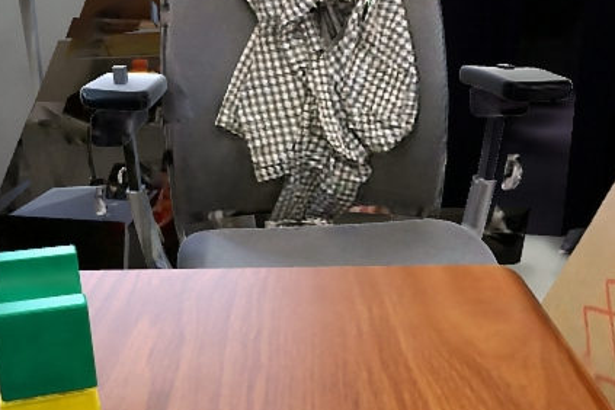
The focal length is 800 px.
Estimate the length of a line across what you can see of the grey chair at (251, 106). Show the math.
Real size ~ 59.2 cm
Endpoints: (87, 106), (528, 106)
Size in the image = 528 - 87 = 441 px
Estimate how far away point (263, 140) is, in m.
1.351
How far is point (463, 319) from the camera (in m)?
0.427
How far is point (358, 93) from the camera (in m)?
1.362
